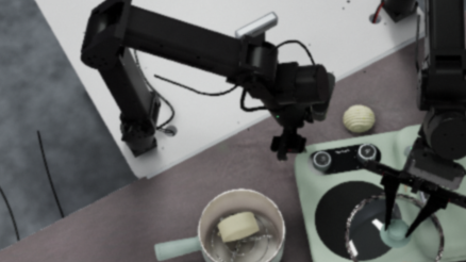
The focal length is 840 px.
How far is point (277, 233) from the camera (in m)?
1.581
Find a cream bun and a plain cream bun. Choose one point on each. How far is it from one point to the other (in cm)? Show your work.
Cream bun: at (359, 115), depth ≈ 162.9 cm
Plain cream bun: at (230, 225), depth ≈ 153.0 cm
Difference in the image plane ≈ 33.0 cm
Depth difference = 162.9 - 153.0 = 9.9 cm
Straight-line distance = sqrt(difference in the image plane^2 + depth difference^2) = sqrt(33.0^2 + 9.9^2) = 34.5 cm
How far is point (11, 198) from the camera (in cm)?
253.1
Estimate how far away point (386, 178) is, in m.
1.299
